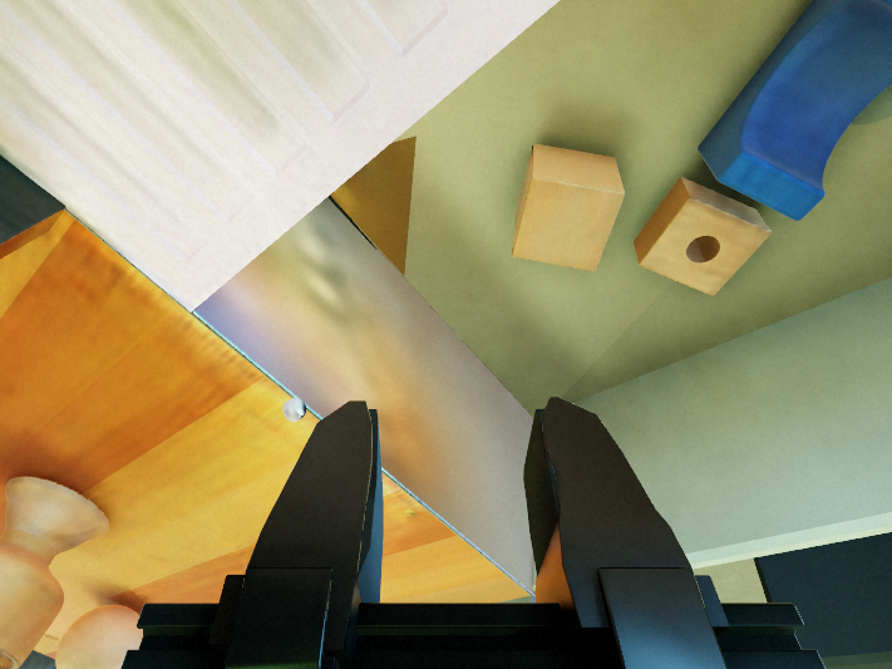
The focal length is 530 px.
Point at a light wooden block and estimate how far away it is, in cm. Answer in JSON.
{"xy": [570, 208], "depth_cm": 16.7}
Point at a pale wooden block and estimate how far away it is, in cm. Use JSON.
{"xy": [704, 224], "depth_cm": 17.6}
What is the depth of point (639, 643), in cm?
6.9
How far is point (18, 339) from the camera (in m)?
0.160
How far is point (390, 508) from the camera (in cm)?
18.5
